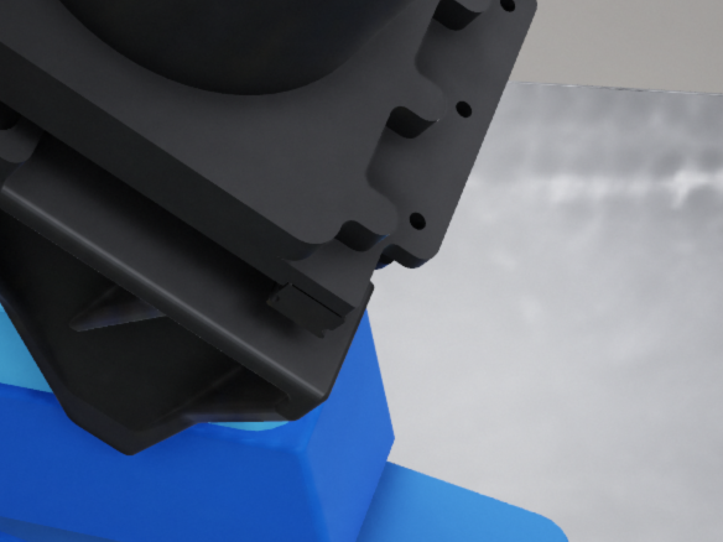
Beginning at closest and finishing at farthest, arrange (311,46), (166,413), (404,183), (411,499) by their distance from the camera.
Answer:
(311,46), (404,183), (166,413), (411,499)

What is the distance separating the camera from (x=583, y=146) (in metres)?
0.655

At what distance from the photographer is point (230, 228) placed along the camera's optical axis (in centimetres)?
36.0

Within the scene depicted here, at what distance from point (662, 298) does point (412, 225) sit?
255 mm

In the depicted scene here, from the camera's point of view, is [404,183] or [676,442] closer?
[404,183]

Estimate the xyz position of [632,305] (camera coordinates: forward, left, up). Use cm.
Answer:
(62.5, -5.9, -0.7)

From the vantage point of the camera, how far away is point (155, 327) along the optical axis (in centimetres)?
41.3

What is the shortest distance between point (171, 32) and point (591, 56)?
1661mm

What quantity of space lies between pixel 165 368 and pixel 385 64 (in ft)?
0.230

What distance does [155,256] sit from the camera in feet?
1.226

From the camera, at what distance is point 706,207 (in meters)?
0.641

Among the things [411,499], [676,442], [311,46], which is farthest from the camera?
[676,442]

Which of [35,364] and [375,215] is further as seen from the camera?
[35,364]

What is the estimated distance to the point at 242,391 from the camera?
1.322 ft

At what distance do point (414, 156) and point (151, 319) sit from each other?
0.179 ft

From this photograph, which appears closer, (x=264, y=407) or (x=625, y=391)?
(x=264, y=407)

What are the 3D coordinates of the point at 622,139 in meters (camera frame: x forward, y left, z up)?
(0.655, -0.059, 0.030)

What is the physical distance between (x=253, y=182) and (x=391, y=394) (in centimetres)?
26.1

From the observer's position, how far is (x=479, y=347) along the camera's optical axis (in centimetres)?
62.1

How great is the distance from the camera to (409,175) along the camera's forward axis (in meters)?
0.377

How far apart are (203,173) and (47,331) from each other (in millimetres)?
80

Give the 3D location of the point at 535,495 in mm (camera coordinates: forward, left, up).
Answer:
(596, -36, -46)

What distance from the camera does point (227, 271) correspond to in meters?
0.379
